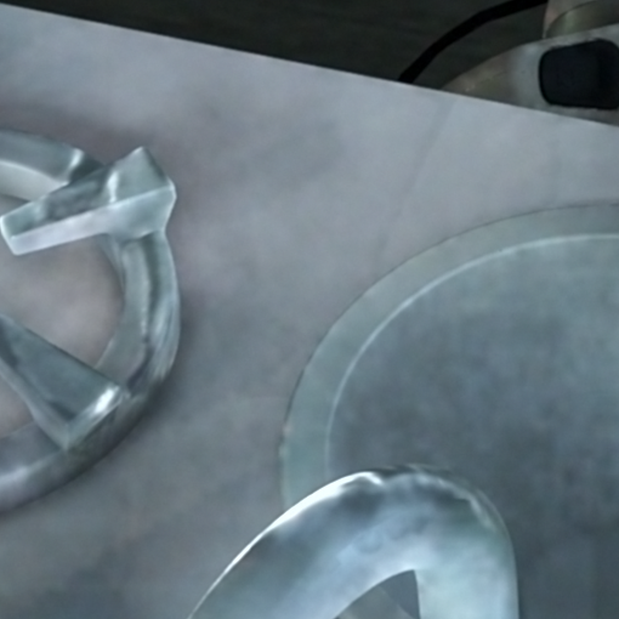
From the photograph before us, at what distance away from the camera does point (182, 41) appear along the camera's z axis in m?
0.81

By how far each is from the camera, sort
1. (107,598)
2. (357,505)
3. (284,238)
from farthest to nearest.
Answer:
(284,238)
(107,598)
(357,505)

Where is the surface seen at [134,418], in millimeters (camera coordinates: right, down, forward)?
(-44, 28, 712)

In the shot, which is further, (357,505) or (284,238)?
(284,238)

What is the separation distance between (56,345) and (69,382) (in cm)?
4.5

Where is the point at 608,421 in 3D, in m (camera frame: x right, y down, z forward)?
(0.082, 0.031, 0.765)

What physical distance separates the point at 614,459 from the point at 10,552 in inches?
6.87

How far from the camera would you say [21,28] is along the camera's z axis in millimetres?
817

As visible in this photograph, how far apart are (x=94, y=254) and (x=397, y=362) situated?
87 mm

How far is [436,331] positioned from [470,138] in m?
0.06

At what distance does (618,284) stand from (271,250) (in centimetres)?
9.4

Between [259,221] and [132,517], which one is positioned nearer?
[132,517]

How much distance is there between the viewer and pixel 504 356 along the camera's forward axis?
29.91 inches

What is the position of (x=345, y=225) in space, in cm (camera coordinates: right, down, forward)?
(1.0, -2.3, 75.5)

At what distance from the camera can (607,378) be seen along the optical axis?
0.76 m

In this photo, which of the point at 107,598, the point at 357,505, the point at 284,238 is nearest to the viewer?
the point at 357,505

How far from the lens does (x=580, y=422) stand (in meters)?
0.77

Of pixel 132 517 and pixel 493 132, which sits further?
pixel 493 132

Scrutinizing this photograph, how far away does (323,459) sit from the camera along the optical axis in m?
0.70

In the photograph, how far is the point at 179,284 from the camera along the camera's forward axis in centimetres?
74.5

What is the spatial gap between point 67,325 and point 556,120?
5.85 inches

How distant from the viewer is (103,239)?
752mm

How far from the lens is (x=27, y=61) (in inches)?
31.78
